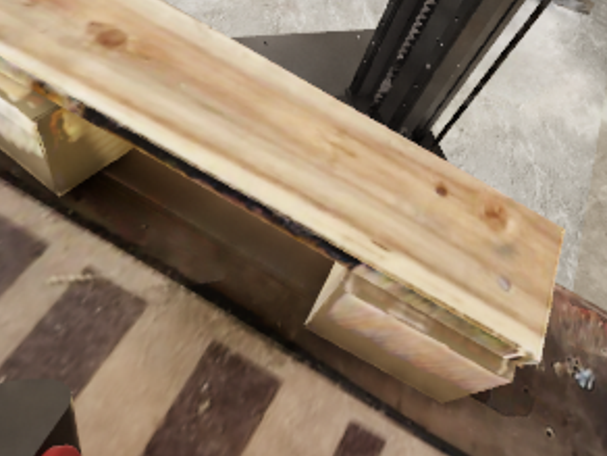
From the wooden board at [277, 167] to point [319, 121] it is 3.6 cm.
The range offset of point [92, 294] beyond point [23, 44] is 4.4 cm.
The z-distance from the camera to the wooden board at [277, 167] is 23.1 cm.
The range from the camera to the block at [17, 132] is 25.4 cm.
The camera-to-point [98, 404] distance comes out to 25.3 cm.
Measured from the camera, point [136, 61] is 23.9 cm away.
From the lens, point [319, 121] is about 24.8 cm away.
